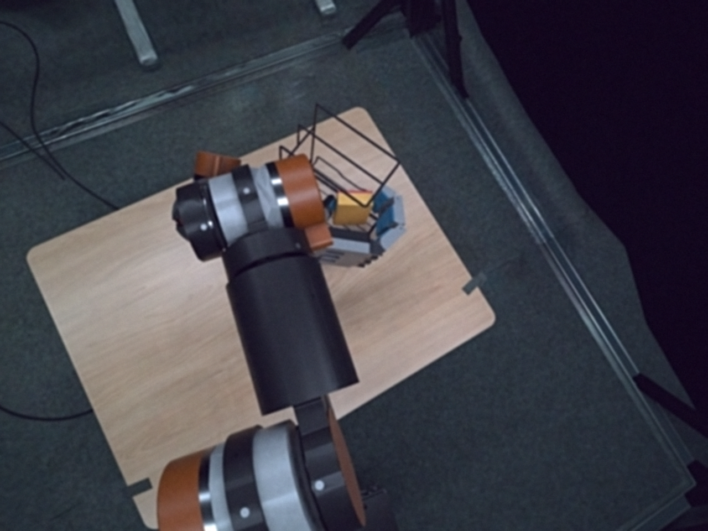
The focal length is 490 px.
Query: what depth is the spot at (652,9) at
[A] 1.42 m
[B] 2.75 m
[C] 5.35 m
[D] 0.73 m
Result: [A]
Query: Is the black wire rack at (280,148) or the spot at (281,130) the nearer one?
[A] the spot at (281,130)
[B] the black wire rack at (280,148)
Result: [B]
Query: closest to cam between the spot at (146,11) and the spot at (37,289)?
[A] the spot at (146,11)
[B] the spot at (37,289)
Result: [B]
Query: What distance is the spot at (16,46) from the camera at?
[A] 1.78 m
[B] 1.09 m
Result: [A]
